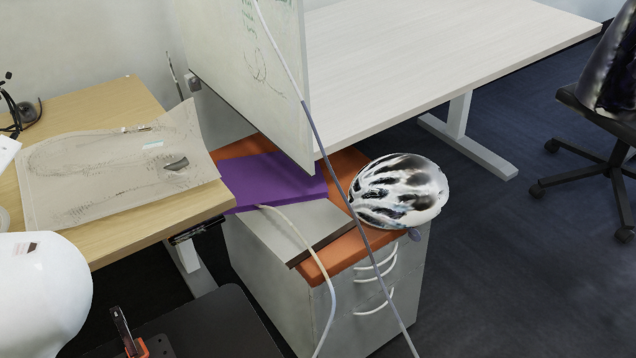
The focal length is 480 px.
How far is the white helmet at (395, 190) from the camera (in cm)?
117.4
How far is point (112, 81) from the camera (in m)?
1.508
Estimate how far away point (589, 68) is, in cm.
168.8
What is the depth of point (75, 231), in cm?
101.4
